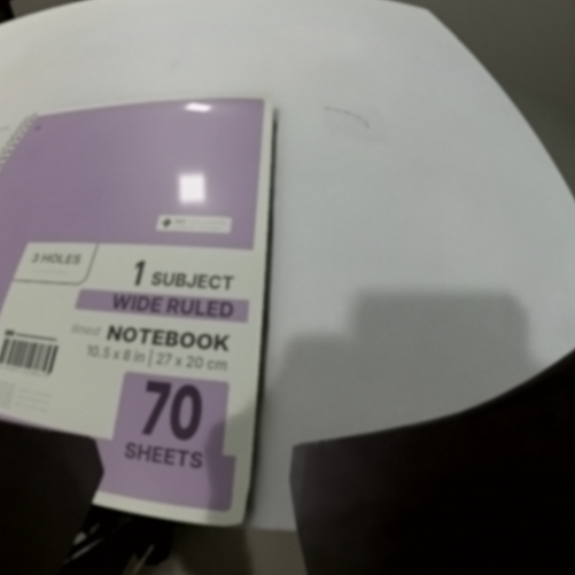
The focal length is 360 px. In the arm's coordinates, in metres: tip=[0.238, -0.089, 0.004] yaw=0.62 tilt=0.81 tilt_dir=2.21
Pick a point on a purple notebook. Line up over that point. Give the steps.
Purple notebook: pixel (24, 300)
Spot straight below the gripper: (213, 467)
Error right in the picture ≈ -0.100 m
Error up in the picture ≈ 0.071 m
Picture right, in the arm's axes = (cos(yaw), sin(yaw)) = (cos(0.62), sin(0.62)) = (0.814, 0.581)
Picture up, in the arm's axes = (-sin(yaw), cos(yaw)) = (-0.581, 0.814)
Move = error right × picture right + error up × picture up = -0.100 × (0.814, 0.581) + 0.071 × (-0.581, 0.814) = (-0.123, 0.000) m
Goal = tip + move = (0.238, -0.089) + (-0.123, 0.000) = (0.115, -0.089) m
Distance to move = √((-0.123)² + 0.000²) = 0.123 m
Lined up before the move (within 0.02 m)? 0.123 ≥ 0.02, so no
